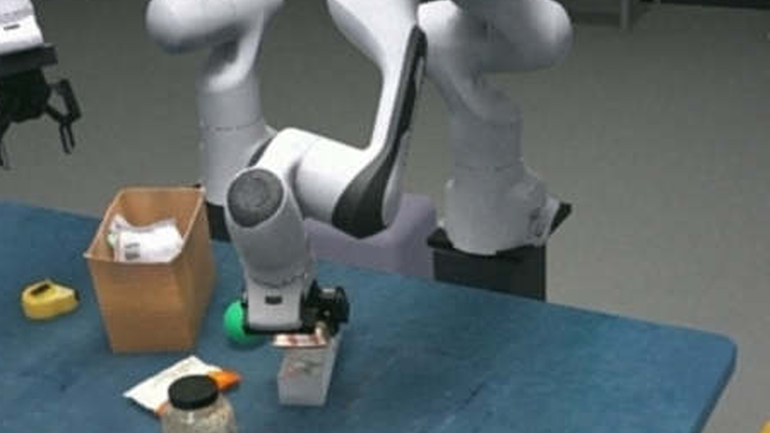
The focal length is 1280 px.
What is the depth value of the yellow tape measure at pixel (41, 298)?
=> 2.0 m or so.
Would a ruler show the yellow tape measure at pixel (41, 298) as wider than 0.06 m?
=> Yes
